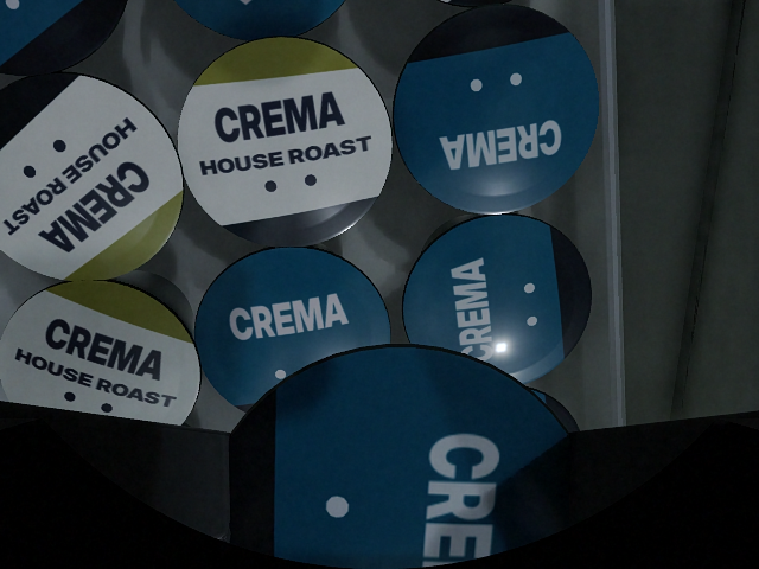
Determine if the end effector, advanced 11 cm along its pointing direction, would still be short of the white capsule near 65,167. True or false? false
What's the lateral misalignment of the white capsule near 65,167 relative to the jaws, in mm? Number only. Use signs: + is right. -57
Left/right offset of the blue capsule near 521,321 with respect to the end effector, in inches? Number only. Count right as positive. 1.1
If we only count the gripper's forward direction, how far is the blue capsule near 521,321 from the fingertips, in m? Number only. 0.076
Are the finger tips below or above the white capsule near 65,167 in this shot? below
